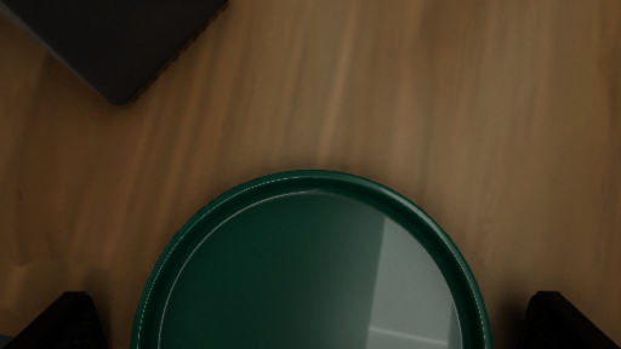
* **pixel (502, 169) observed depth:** 13 cm
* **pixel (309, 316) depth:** 12 cm
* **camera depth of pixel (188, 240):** 12 cm
